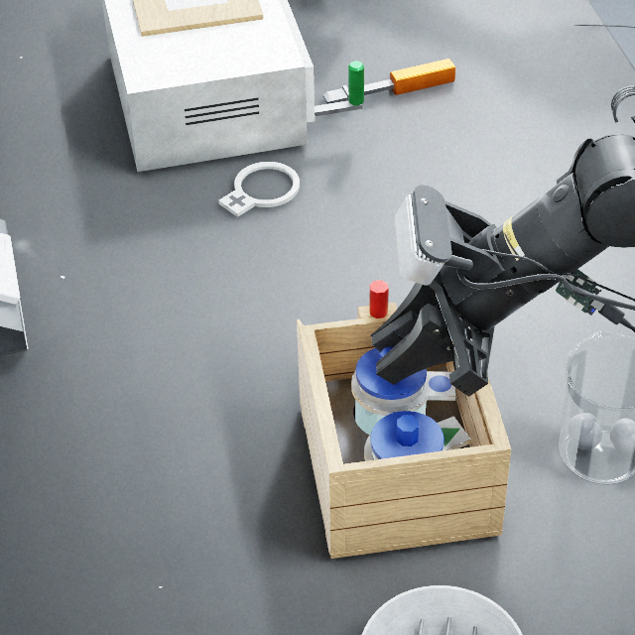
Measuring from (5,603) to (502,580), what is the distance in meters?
0.36

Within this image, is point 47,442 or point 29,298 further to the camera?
point 29,298

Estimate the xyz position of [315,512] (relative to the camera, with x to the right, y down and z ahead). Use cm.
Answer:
(-0.2, 14.9, 118.7)

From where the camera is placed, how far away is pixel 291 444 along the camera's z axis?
1.24 m

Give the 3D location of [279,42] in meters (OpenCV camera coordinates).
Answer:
(-0.036, -0.259, 1.457)

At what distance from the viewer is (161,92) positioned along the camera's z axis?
1.41 m

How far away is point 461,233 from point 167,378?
0.31 metres

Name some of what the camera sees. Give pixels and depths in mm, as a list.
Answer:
- cross tag (232, 199): 1438 mm
- pin (379, 302): 1190 mm

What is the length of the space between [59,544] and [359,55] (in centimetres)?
66.3

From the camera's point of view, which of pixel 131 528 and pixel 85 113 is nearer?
pixel 131 528

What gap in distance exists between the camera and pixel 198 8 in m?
1.49

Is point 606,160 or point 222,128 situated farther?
point 222,128

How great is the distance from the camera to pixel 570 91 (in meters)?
1.55

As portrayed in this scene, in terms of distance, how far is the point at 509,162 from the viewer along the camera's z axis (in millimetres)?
1477

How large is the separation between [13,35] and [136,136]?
28.3 cm

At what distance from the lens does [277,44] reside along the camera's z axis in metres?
1.46

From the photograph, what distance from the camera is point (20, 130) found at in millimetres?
1526

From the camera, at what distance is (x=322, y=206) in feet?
4.71
